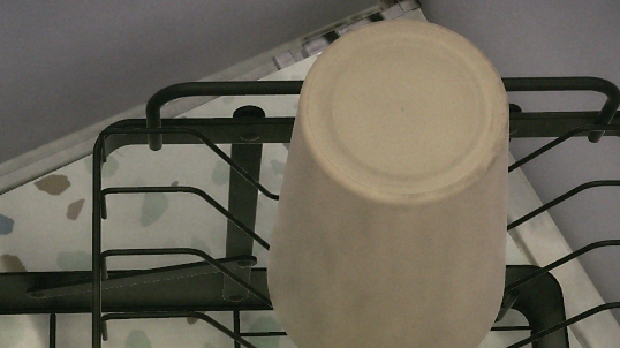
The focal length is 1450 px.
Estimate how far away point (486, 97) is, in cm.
41.9
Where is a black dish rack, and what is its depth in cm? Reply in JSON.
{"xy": [205, 288], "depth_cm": 69.6}
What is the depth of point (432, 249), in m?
0.43
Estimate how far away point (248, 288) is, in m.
0.51
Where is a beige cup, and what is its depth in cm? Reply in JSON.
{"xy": [385, 244], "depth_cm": 42.7}
